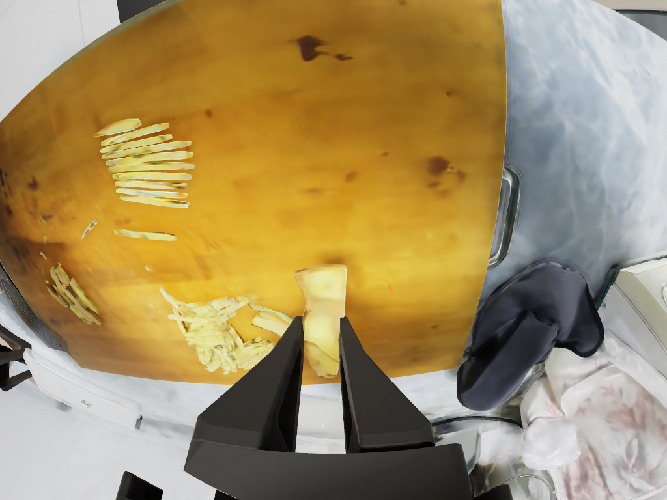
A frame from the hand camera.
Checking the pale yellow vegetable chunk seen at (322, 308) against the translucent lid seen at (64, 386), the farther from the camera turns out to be the translucent lid.
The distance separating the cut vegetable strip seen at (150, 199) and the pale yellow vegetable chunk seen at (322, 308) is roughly 6 inches.
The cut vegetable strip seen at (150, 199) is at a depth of 7 inches.
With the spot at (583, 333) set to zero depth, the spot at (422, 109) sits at -4 inches.
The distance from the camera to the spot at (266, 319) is 9 inches.
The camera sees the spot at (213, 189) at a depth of 7 inches.
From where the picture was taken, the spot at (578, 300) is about 9 inches away.
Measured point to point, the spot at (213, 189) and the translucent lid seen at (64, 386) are 14 inches apart.
